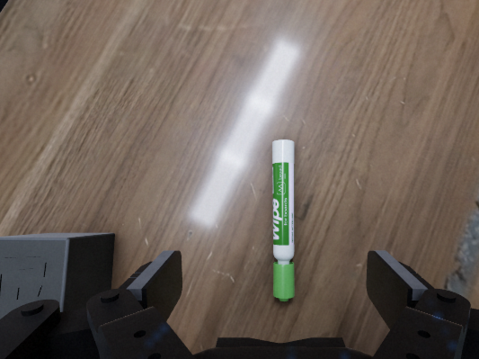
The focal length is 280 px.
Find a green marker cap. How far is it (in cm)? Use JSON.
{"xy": [284, 273], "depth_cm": 21.4}
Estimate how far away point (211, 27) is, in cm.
25.8
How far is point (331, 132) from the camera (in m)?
0.245
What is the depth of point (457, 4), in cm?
26.2
